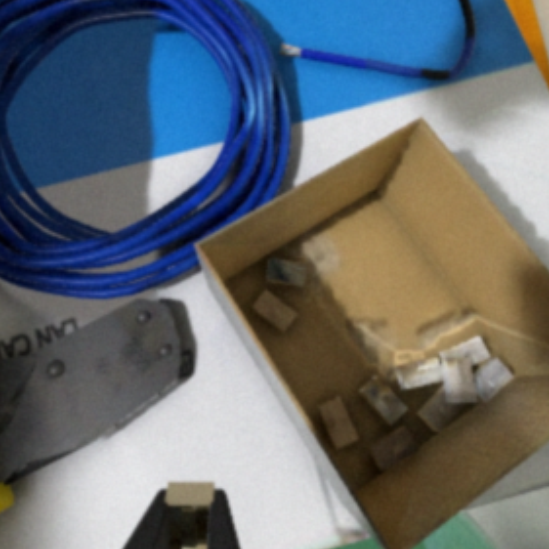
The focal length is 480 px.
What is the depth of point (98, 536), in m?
0.23
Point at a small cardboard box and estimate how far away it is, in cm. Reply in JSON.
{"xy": [395, 241], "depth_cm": 26.8}
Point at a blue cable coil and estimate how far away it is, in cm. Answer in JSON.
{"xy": [42, 266], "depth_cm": 24.5}
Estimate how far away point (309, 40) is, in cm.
30.6
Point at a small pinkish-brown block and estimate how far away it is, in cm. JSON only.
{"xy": [280, 313], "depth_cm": 24.8}
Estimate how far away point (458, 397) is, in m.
0.23
